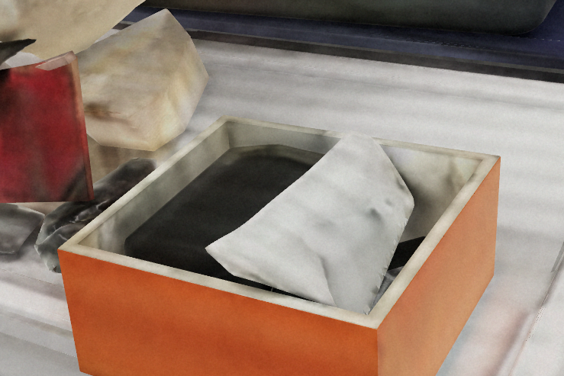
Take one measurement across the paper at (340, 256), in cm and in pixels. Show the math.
Physical size ≈ 5.6 cm
Opposite edges: (286, 189), (374, 298)
Size in the image = √((374 - 286)² + (298 - 189)²) = 140 px
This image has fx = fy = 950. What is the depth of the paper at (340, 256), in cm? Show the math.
Depth = focal length × physical size / size in the image = 950 × 5.6 / 140 = 38.0 cm
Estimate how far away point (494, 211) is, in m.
0.398
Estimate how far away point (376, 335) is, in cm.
30.3
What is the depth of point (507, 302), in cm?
40.5
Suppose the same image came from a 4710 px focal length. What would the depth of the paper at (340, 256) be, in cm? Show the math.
Depth = focal length × physical size / size in the image = 4710 × 5.6 / 140 = 188.4 cm
